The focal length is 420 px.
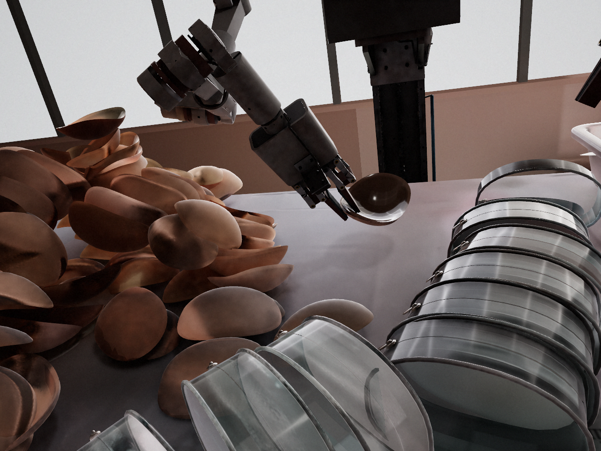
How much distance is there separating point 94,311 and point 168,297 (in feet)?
0.337

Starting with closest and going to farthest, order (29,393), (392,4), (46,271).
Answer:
(29,393) → (46,271) → (392,4)

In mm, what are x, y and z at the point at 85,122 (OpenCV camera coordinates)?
(-337, -161, 663)

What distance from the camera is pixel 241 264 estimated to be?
2.040ft

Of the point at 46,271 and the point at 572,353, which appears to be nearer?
the point at 572,353

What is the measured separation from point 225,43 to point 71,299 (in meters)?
0.573

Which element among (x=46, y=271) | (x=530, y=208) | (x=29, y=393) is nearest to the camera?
(x=29, y=393)

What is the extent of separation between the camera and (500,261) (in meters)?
0.418

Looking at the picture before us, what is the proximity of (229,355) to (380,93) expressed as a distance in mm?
932

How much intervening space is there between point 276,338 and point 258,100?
11.03 inches

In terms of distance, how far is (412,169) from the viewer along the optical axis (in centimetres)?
127.1

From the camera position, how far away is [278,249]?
642 mm

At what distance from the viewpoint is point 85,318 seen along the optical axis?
0.591 metres

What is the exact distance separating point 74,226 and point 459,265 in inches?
21.62

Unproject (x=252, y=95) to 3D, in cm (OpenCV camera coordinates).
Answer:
(-5.4, -14.7, 47.9)

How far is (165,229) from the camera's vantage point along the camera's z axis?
0.618 meters

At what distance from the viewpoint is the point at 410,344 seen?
345 mm

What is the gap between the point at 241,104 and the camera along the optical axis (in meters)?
0.490

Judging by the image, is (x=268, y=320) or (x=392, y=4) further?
(x=392, y=4)

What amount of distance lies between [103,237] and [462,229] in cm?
51.1

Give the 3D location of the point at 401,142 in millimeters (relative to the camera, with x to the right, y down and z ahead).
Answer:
(289, -239, 1213)

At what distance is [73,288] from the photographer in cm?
59.5

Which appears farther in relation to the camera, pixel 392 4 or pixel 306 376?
pixel 392 4
